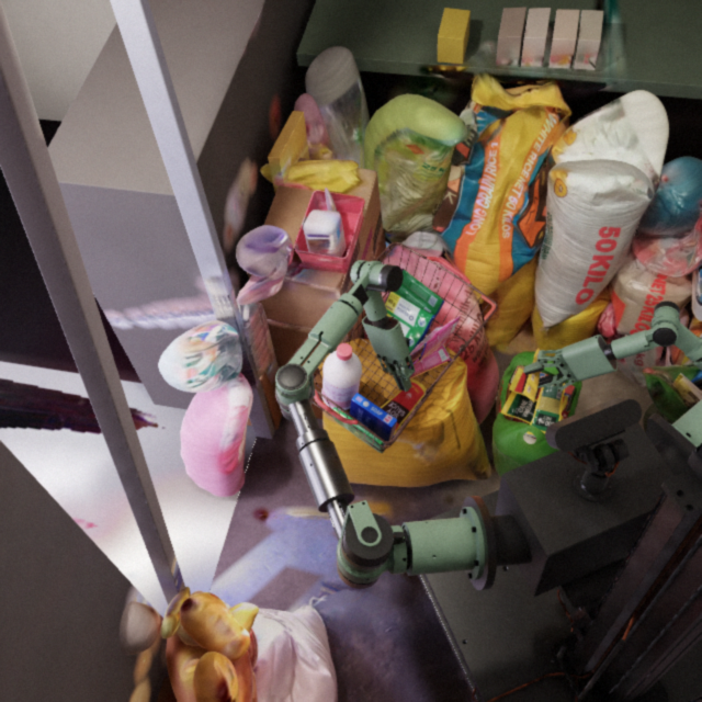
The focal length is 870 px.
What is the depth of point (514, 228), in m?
2.30
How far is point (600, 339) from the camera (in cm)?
200.8
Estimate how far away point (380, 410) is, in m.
2.03
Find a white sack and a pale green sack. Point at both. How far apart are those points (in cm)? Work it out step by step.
White sack: pixel (592, 170), depth ≈ 210.8 cm
Pale green sack: pixel (392, 145), depth ≈ 224.5 cm
Gap in the image plane ≈ 49.1 cm
Depth gap = 224.5 - 210.8 = 13.7 cm
Straight-line distance = √(gap in the image plane² + depth gap²) = √(49.1² + 13.7²) = 51.0 cm
